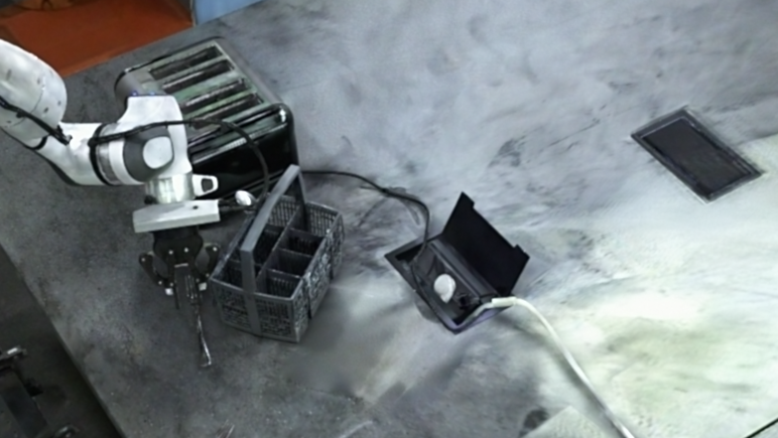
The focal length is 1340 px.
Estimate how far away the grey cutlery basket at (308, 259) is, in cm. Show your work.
Actual size: about 25.7 cm
Edges: (242, 331), (312, 201)
Apparent size = sqrt((312 - 242)^2 + (331 - 201)^2) = 148 px
Distance = focal length * actual size / apparent size = 1340 * 25.7 / 148 = 232.7 cm
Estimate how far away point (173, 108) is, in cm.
214.2
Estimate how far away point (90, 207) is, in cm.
248.7
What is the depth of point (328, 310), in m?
2.32
